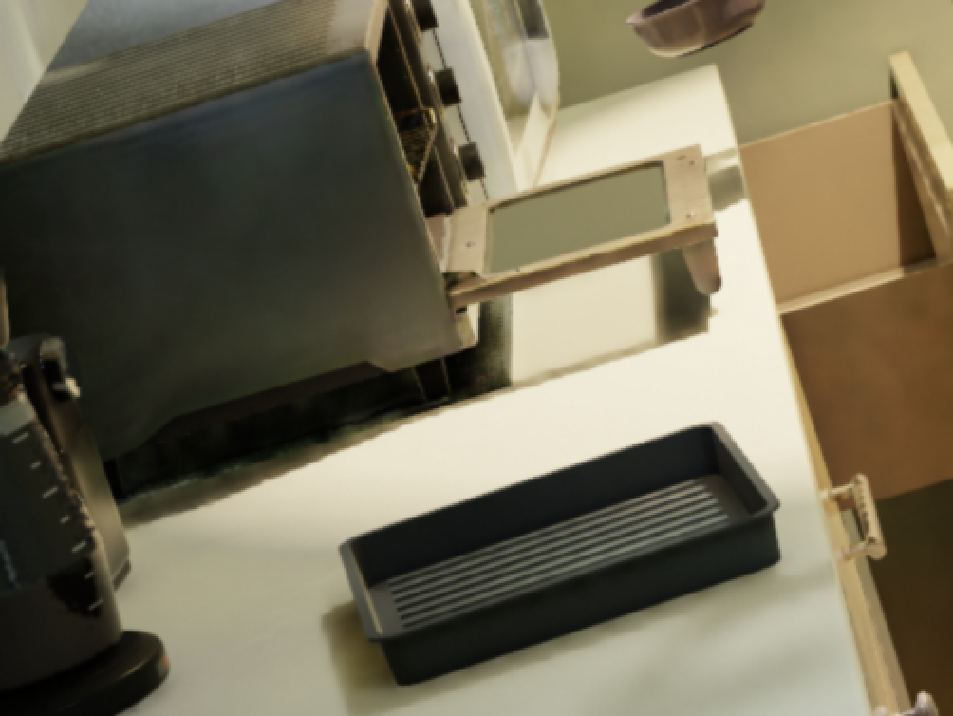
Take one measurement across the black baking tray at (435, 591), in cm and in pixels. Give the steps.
Actual size ≈ 24.9 cm
Edges: (360, 618), (768, 484)
Size in the image = √((768 - 360)² + (618 - 484)²) = 429 px
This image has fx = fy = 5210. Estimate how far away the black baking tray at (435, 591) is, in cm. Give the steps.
Depth = focal length × actual size / size in the image = 5210 × 24.9 / 429 = 302.4 cm
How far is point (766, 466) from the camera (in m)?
3.17
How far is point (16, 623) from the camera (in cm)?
303.0
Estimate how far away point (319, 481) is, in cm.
351.0
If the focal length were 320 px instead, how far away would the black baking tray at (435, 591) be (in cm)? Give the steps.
Depth = focal length × actual size / size in the image = 320 × 24.9 / 429 = 18.6 cm
